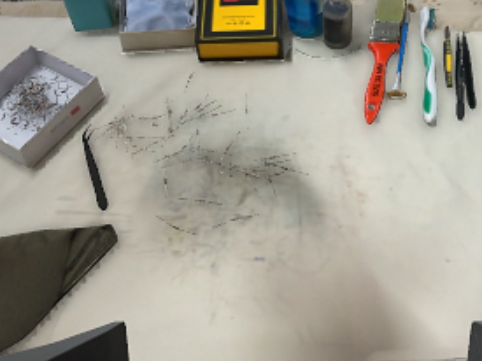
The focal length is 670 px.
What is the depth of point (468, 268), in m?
0.702
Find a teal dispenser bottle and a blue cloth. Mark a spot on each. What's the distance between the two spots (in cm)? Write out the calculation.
Teal dispenser bottle: pixel (97, 9), depth ≈ 86.3 cm
Blue cloth: pixel (160, 4), depth ≈ 87.7 cm
Difference across the image ≈ 7.9 cm
Depth difference = 87.7 - 86.3 = 1.4 cm
Total distance = √(difference across the image² + depth difference²) = √(7.9² + 1.4²) = 8.0 cm
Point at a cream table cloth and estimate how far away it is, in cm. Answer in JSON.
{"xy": [479, 232], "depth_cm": 72.3}
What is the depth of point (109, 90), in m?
0.841
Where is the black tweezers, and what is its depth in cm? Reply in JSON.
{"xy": [104, 202], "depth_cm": 75.3}
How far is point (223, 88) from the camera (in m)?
0.837
